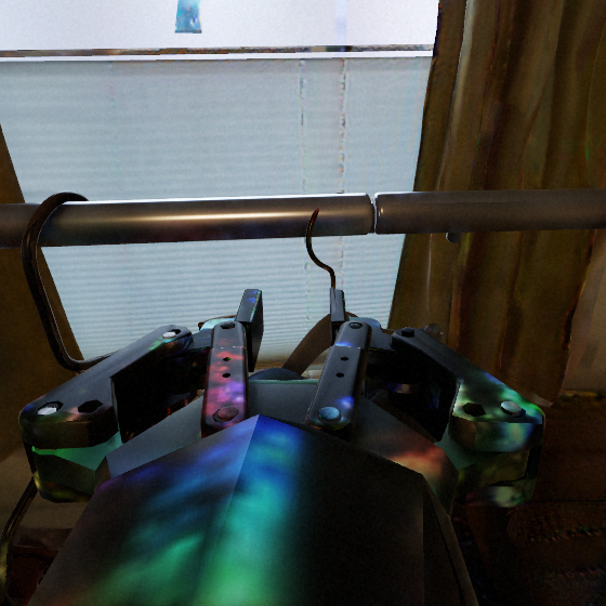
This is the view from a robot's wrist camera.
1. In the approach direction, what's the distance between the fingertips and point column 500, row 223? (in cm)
Still 4 cm.
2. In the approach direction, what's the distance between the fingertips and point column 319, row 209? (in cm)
Still 3 cm.
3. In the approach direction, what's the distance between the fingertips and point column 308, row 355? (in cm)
Still 5 cm.
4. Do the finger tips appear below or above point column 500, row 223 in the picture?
The finger tips appear below point column 500, row 223 in the picture.
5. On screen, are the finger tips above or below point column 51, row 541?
The finger tips appear above point column 51, row 541 in the image.
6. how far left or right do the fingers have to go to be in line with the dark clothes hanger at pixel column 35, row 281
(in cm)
Roughly 12 cm left for the dark clothes hanger at pixel column 35, row 281.
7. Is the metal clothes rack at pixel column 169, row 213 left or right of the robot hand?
Left, as far as I can tell.
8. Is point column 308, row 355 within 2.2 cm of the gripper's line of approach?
no
